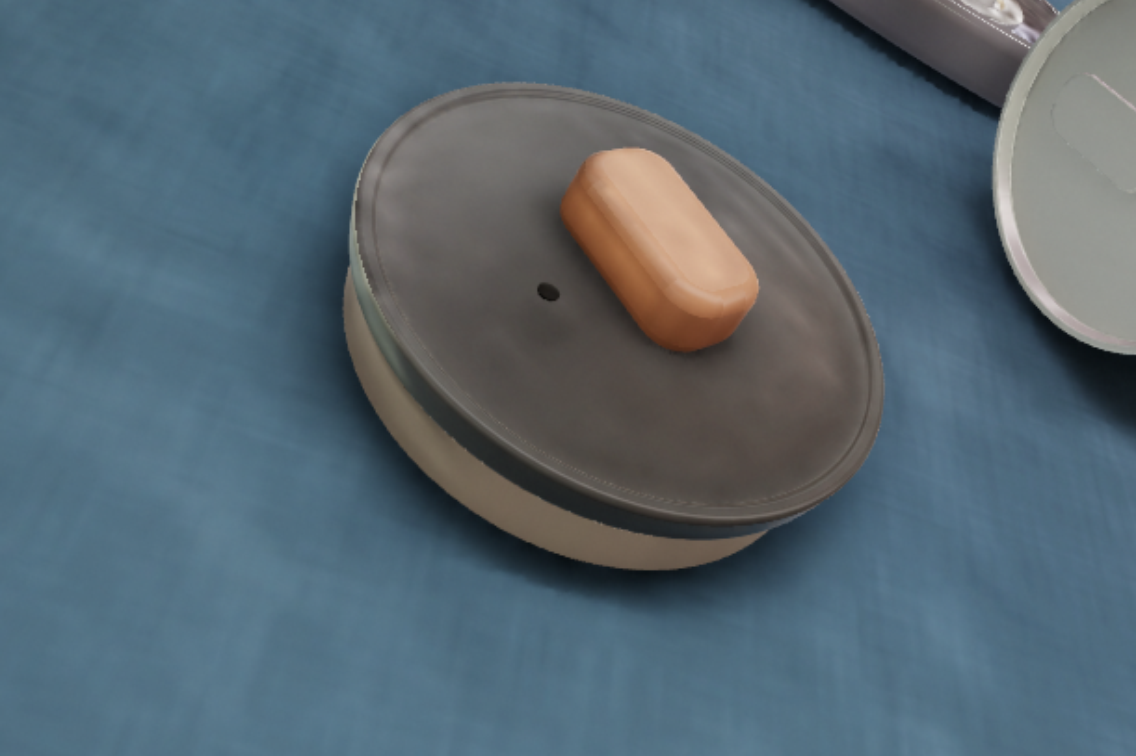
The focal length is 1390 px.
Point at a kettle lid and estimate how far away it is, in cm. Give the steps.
Pixel: (523, 272)
Endpoints: (351, 208), (862, 463)
Size in pixels = √((862 − 351)² + (463 − 208)²) = 571 px
True size ≈ 5.5 cm
Distance = focal length × true size / size in pixels = 1390 × 5.5 / 571 = 13.4 cm
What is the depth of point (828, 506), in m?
0.151
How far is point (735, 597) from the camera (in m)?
0.136
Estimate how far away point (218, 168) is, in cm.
14.3
